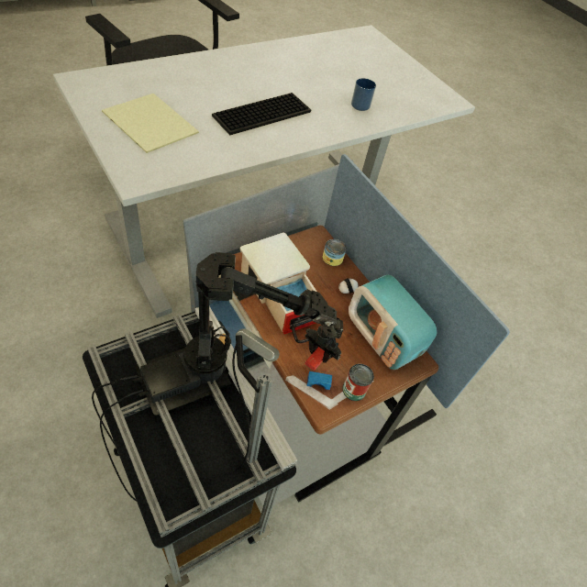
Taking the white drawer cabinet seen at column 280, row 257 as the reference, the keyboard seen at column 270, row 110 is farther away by 0.48 m.
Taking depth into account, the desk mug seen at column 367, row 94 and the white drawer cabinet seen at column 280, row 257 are 0.90 m apart.
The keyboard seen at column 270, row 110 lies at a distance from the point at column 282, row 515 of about 1.44 m.
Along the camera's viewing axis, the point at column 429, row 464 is 1.90 m out.
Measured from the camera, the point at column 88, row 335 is 2.05 m away.
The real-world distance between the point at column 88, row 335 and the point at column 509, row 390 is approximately 1.75 m.
